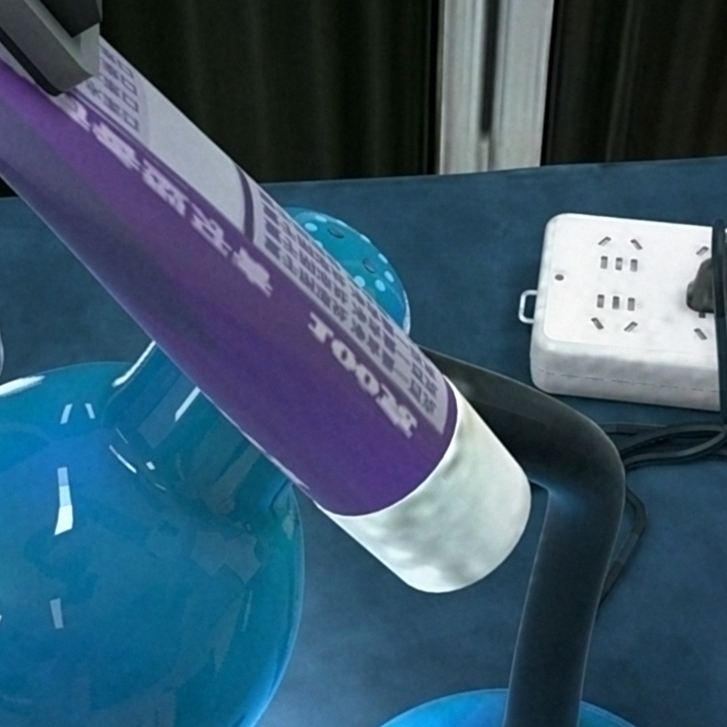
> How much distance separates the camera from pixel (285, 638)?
~41.4 centimetres
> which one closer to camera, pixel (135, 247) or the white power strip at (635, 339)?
Pixel (135, 247)
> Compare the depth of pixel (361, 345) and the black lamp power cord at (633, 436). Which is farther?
The black lamp power cord at (633, 436)
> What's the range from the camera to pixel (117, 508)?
~38.1 centimetres
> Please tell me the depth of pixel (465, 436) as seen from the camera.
~30.5 centimetres
